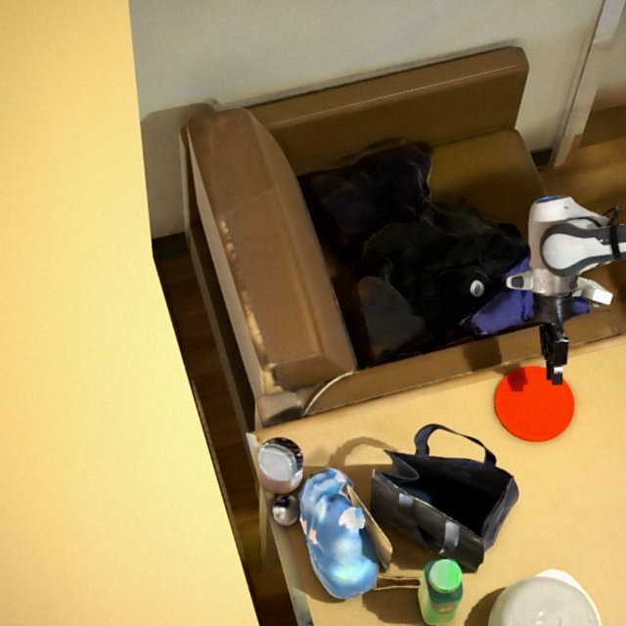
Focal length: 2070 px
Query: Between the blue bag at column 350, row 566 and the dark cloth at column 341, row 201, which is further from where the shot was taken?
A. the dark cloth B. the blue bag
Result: A. the dark cloth
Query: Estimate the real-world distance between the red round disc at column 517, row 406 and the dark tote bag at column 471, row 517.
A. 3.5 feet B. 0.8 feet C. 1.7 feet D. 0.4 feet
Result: B. 0.8 feet
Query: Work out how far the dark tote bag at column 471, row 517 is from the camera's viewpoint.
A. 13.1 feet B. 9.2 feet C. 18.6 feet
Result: A. 13.1 feet
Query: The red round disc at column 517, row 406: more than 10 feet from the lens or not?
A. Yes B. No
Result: A. Yes
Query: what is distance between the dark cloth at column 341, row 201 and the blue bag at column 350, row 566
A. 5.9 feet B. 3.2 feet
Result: B. 3.2 feet
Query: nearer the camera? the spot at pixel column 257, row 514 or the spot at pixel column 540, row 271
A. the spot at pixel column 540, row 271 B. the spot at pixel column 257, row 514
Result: A. the spot at pixel column 540, row 271
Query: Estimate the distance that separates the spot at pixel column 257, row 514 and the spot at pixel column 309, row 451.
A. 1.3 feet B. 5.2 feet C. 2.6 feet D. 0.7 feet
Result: C. 2.6 feet
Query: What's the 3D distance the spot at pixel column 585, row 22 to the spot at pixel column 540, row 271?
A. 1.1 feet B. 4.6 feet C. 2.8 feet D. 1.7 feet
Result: C. 2.8 feet
